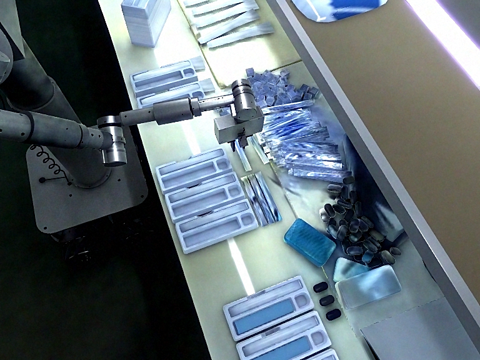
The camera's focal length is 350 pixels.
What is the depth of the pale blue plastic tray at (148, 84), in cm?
131.2
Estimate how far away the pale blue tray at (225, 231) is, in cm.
105.4
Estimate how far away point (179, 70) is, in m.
1.33
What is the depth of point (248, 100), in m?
0.89
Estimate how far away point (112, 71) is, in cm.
228.6
